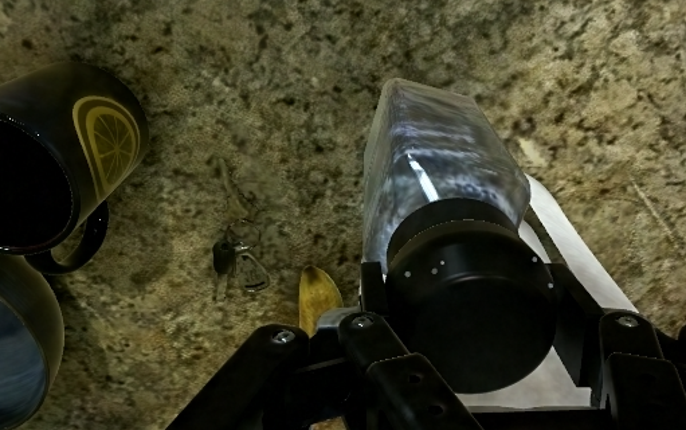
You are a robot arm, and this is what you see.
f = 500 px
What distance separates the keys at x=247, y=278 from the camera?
Approximately 404 millimeters
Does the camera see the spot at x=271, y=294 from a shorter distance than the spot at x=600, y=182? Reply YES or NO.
NO
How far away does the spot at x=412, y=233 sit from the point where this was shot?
Approximately 160 millimeters
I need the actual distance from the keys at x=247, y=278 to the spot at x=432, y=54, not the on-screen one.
Approximately 220 millimeters
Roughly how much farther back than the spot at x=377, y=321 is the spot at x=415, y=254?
Approximately 21 millimeters
